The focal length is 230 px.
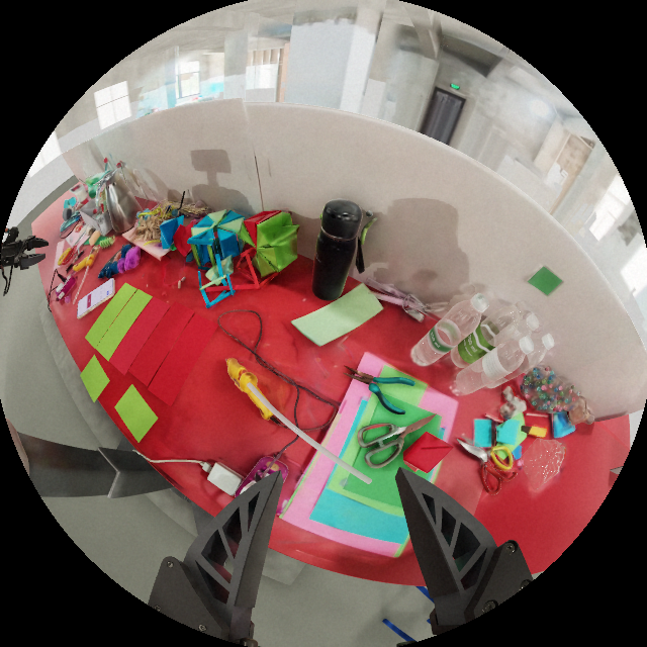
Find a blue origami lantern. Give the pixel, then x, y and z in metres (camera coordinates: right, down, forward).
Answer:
(225,244), at (-0.243, -0.198, 0.512)

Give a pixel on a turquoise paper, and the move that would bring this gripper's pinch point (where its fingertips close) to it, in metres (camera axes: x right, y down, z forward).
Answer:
(480, 435), offset (0.365, 0.185, 0.312)

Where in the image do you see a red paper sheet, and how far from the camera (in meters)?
[176, 367], 0.411 meters

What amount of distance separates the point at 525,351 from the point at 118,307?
3.120 feet

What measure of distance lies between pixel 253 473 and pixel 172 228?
67.9 centimetres

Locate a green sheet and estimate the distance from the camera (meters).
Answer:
(92, 380), 0.344 meters

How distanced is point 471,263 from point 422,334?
0.741 feet

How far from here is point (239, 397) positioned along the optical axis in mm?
405

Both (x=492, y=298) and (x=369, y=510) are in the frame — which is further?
(x=492, y=298)

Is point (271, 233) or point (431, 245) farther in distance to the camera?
point (271, 233)

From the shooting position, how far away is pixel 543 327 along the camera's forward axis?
1.162ft

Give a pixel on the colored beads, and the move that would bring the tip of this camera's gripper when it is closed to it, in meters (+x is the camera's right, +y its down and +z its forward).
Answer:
(534, 383), offset (0.618, 0.098, 0.362)

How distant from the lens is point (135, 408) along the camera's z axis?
0.345 m

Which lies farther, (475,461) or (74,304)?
(74,304)

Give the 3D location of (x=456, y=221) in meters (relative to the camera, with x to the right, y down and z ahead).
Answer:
(0.226, -0.173, 0.318)

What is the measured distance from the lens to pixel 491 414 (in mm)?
439

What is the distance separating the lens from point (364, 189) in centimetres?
36.3

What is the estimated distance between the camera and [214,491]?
30.2 cm

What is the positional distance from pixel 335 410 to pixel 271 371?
0.145 meters

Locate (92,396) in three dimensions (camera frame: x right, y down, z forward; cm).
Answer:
(-55.2, 17.5, 32.5)

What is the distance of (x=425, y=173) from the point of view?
0.277 metres

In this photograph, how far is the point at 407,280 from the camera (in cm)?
50.4
